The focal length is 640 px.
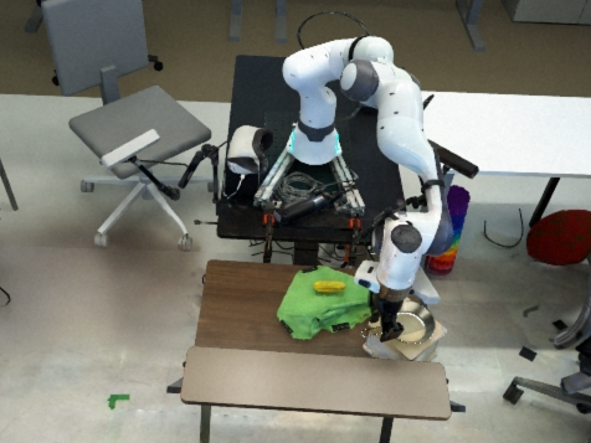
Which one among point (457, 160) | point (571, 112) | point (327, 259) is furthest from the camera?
point (327, 259)

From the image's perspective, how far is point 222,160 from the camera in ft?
10.928

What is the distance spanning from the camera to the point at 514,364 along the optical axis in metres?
2.578

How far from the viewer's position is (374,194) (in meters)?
2.130

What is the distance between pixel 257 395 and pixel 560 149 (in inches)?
61.42

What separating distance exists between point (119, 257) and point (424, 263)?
136.5cm

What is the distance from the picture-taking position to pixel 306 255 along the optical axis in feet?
7.004

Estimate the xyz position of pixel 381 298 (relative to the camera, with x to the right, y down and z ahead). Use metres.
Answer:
(0.201, 0.179, 1.499)

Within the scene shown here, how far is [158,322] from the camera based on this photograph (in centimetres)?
259.8

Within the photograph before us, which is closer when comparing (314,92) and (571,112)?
(314,92)

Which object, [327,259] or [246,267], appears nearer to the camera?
[246,267]

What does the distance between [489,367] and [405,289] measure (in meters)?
1.291

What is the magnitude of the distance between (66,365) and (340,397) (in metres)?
1.362

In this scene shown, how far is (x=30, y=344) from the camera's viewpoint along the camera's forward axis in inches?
97.71

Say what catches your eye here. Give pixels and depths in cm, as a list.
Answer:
- dark elongated cylinder [284, 217]: 194.9 cm
- headset [251, 140]: 197.3 cm

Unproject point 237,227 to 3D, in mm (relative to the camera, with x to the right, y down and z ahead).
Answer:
(-178, 19, 1975)

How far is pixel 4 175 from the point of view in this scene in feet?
9.263

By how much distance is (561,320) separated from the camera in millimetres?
2748
